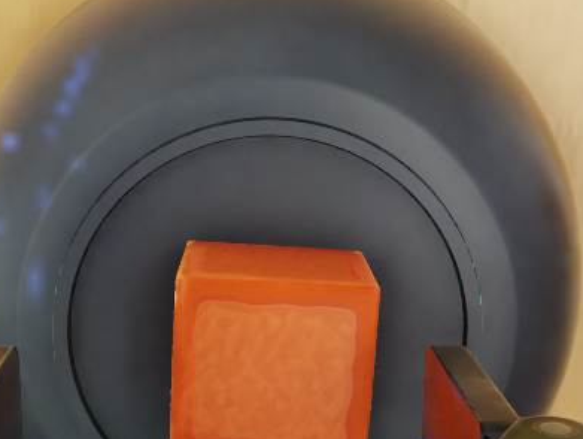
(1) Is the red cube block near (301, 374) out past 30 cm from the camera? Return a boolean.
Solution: false
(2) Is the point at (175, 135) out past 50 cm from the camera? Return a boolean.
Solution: false
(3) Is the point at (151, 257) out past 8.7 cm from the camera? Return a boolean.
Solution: true
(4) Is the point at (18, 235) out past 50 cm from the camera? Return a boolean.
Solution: false
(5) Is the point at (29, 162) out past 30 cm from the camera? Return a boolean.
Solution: false
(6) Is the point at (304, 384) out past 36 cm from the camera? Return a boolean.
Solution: false
